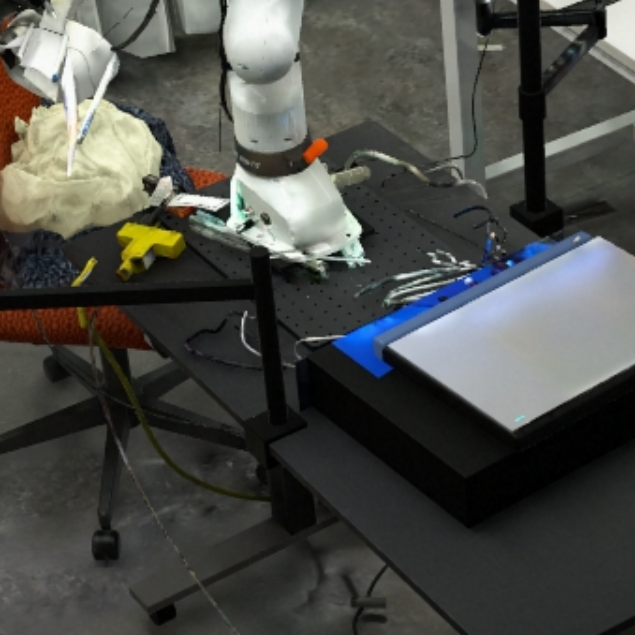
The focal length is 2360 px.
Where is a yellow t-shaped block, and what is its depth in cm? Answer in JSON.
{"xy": [143, 238], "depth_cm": 367.9}
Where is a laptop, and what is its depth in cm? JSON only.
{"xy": [549, 377], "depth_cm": 312.0}
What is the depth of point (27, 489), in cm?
445.5
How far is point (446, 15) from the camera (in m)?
4.572
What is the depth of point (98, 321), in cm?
400.4
